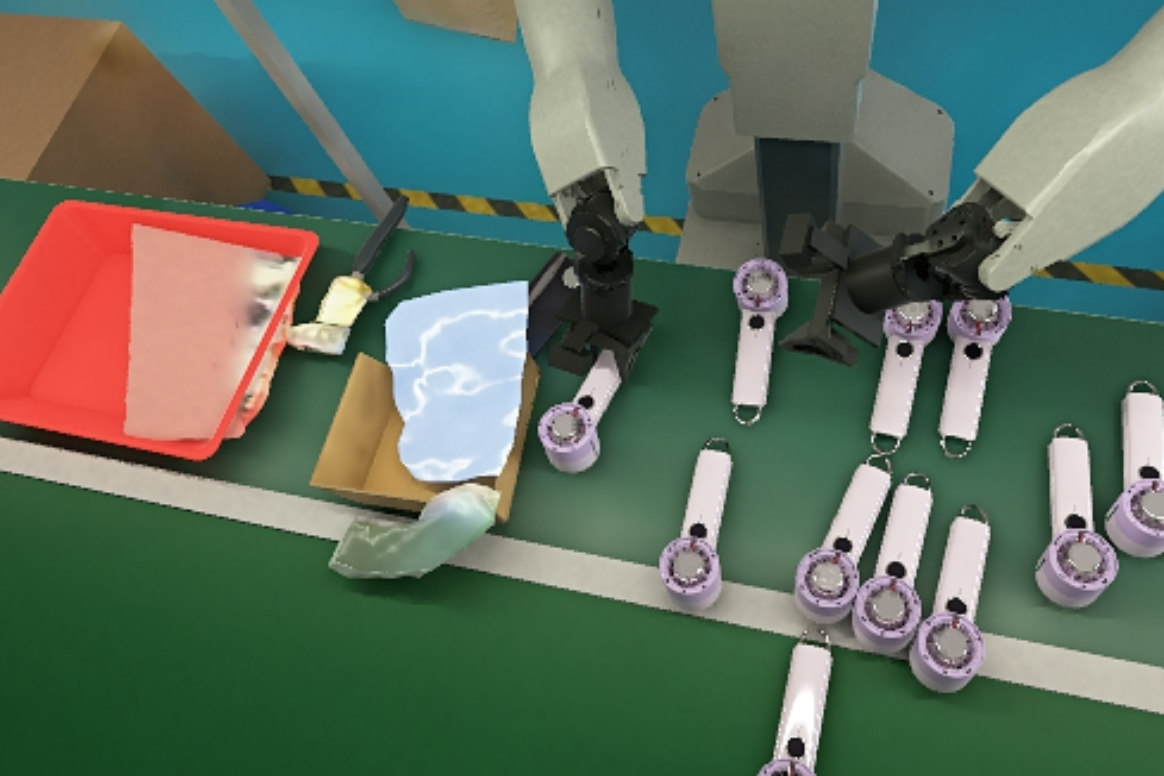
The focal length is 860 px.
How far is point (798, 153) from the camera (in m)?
1.227
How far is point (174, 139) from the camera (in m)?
1.950
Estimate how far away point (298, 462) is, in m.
1.093
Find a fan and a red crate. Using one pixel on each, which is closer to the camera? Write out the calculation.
Fan: at (562, 434), depth ≈ 97.9 cm
Red crate: at (89, 346), depth ≈ 121.5 cm
Comparison: 97.9 < 121.5
Closer to the camera: fan
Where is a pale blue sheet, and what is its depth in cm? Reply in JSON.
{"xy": [436, 339], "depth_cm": 107.9}
